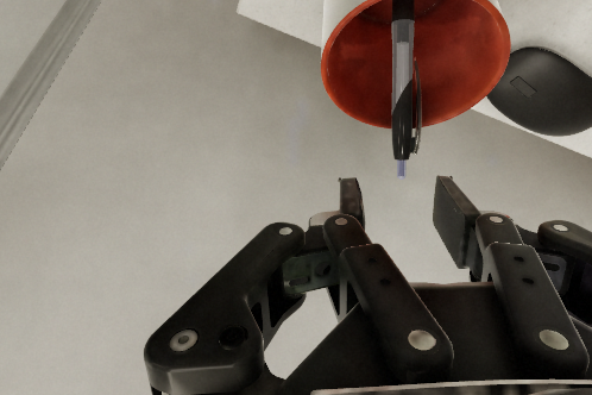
<question>how far r the fingers from the pen at [400, 100]
In cm, please.</question>
<answer>5.1</answer>
<question>The black computer mouse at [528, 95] — how much sideways and how much up or down to line up? In cm, please. Count right and down as positive.</question>
<answer>[+11.9, -2.7]</answer>
<question>Tell me whether the jaws would still fall short of the black computer mouse once pushed 7 centimetres along their axis.</question>
<answer>yes</answer>
<question>Ignoring left-right and up-down, how far ahead of the fingers along the tool axis is the spot at pixel [265, 144]? In cm, please.</question>
<answer>13.0</answer>
